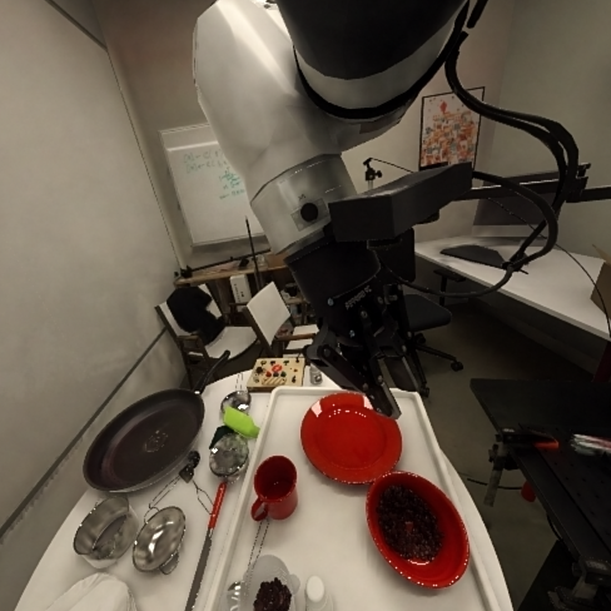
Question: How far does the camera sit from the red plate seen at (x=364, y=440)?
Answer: 666 millimetres.

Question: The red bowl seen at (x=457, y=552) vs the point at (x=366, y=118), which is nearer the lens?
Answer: The point at (x=366, y=118).

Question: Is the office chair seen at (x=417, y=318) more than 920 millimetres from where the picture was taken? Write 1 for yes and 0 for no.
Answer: 1

